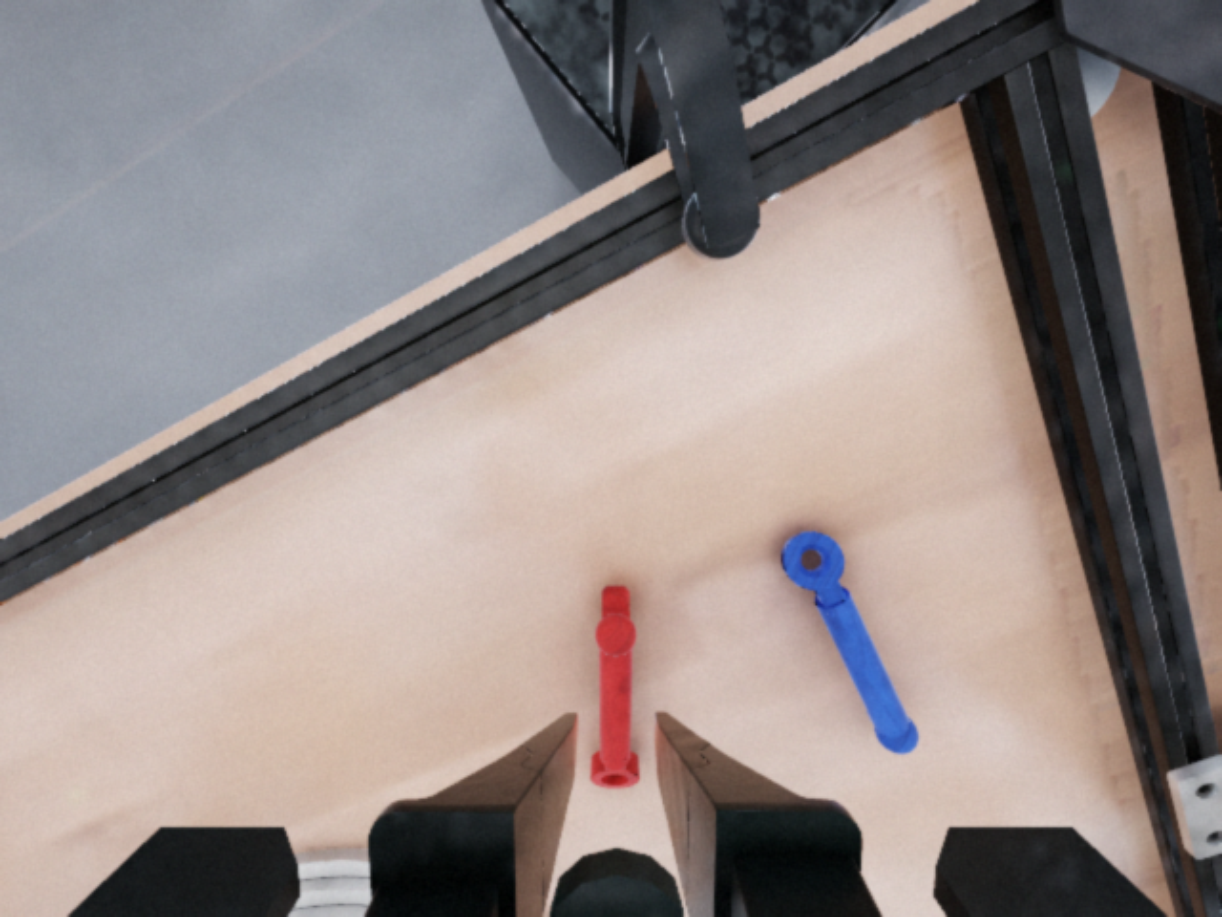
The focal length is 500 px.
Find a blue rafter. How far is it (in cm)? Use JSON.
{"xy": [902, 734], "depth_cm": 19.9}
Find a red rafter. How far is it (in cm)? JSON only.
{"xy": [613, 631], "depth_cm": 18.6}
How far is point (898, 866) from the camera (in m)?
0.256
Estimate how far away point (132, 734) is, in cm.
23.3
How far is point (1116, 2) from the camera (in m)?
0.132
